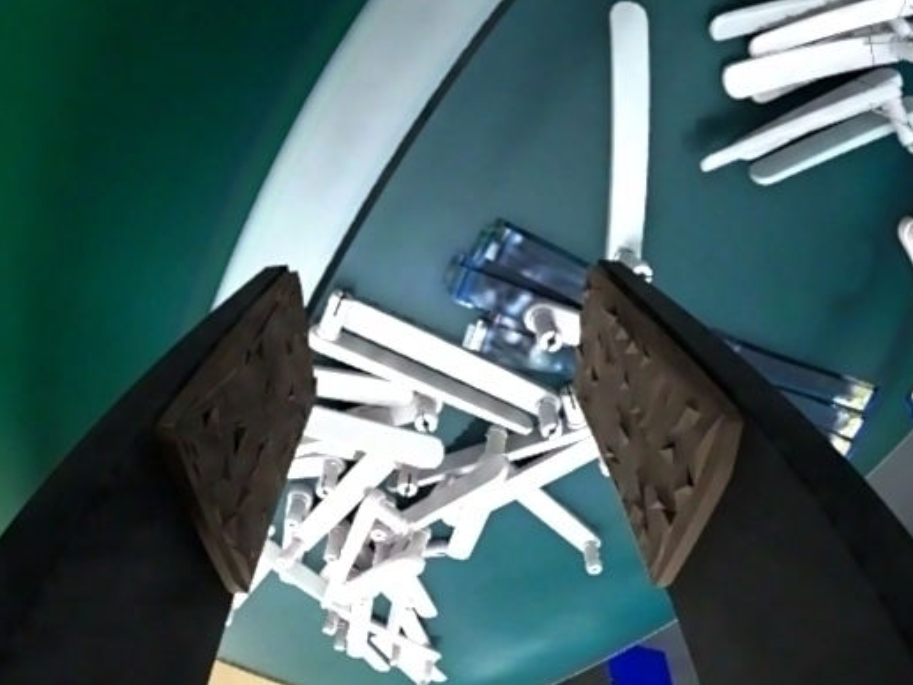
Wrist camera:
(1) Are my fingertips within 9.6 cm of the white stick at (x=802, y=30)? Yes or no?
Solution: no
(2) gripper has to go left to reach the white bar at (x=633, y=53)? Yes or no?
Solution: no
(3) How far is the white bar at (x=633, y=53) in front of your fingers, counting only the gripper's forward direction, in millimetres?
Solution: about 92 mm
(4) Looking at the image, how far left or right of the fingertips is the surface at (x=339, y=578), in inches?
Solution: left 2.1 in
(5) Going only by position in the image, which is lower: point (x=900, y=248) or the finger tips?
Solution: the finger tips
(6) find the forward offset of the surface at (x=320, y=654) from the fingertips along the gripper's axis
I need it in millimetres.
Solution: about 125 mm
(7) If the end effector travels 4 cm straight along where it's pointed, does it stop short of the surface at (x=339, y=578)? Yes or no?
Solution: yes
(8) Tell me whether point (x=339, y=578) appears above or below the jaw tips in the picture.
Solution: below
